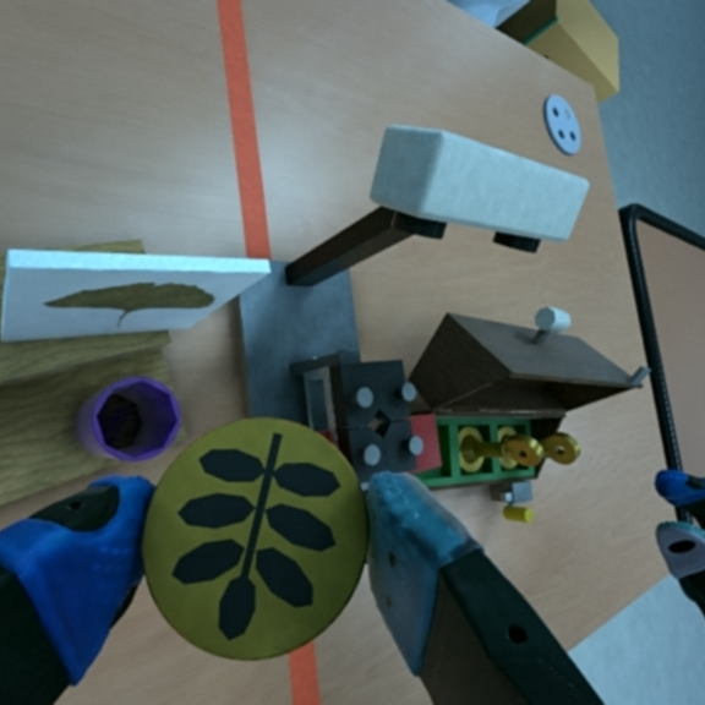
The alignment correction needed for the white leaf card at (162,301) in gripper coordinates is 0.060 metres to the left and 0.015 metres down.
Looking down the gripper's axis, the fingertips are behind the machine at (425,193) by 0.108 metres.
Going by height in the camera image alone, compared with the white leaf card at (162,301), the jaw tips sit lower.
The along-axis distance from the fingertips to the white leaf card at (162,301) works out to 0.119 metres.
